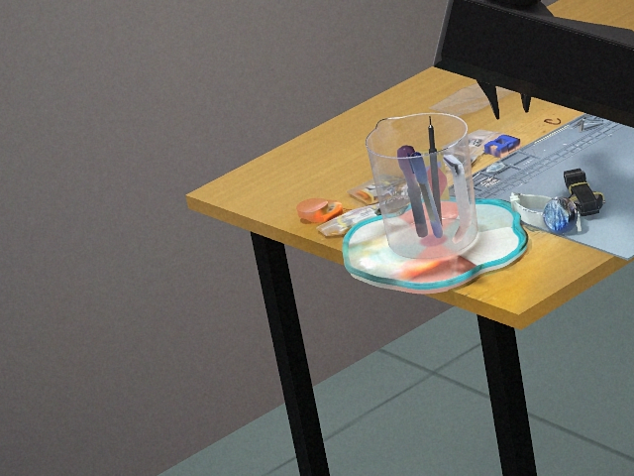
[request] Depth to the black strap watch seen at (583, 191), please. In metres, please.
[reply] 2.92 m.
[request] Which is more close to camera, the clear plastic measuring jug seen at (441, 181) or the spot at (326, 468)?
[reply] The clear plastic measuring jug seen at (441, 181).
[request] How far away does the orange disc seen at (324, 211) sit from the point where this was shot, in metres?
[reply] 3.02 m.
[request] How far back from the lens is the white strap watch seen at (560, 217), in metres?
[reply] 2.87 m.
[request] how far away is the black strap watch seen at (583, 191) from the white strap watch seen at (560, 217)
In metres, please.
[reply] 0.07 m.
